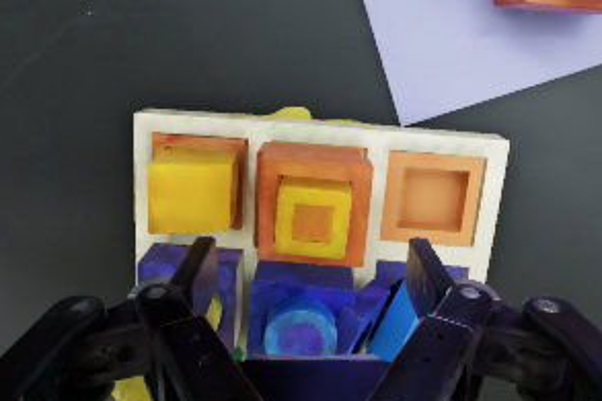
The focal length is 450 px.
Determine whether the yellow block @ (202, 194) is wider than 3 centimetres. Yes.
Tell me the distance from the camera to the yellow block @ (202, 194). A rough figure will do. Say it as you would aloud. Twenty-four centimetres.
